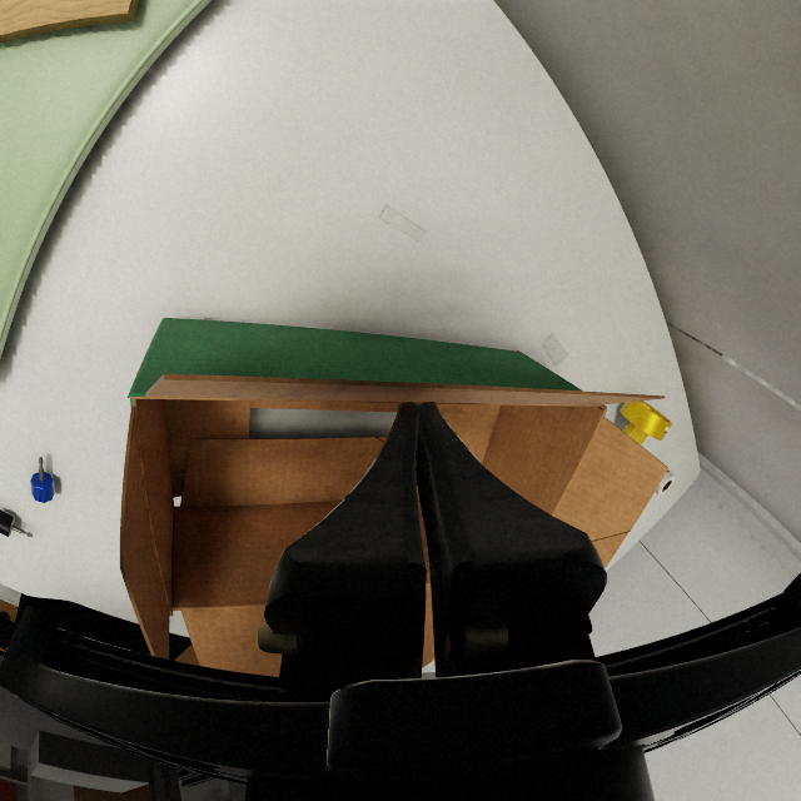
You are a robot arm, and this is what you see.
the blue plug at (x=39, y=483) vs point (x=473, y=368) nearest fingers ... Point (x=473, y=368)
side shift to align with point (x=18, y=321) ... Left 0.221 meters
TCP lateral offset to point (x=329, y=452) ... Left 0.049 meters
